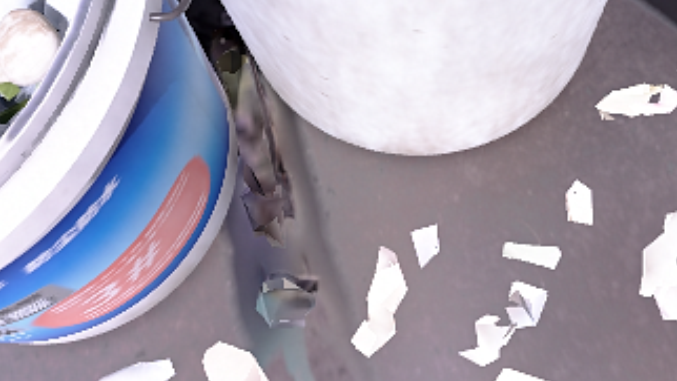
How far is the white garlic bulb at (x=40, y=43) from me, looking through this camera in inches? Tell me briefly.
Close to 23.2 inches.

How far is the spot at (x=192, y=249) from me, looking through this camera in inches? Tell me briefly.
Close to 24.6 inches.

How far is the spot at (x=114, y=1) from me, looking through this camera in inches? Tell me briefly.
Close to 15.3 inches.

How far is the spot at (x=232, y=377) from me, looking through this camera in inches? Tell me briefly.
Close to 24.8 inches.

